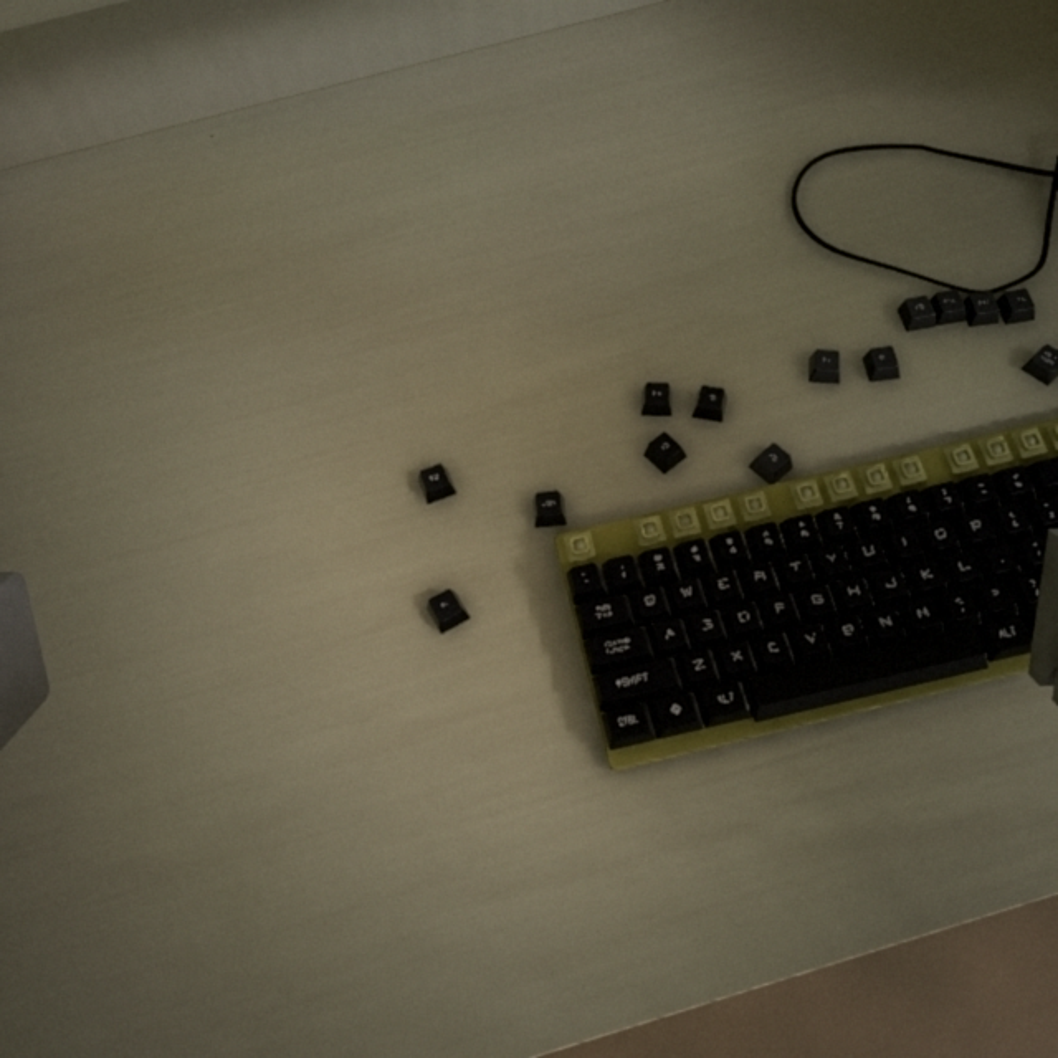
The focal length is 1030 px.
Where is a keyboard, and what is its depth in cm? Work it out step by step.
Position in the image: (751, 660)
Edges: (805, 477), (859, 712)
Size in the image = sqrt((859 - 805)^2 + (712 - 477)^2) = 241 px
True size ≈ 12.4 cm
Distance from the camera = focal length * true size / size in the image = 1030 * 12.4 / 241 = 53.0 cm
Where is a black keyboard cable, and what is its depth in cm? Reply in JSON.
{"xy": [1034, 271], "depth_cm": 61.7}
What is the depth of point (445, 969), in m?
0.466
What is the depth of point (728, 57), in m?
0.730
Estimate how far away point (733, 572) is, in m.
0.519
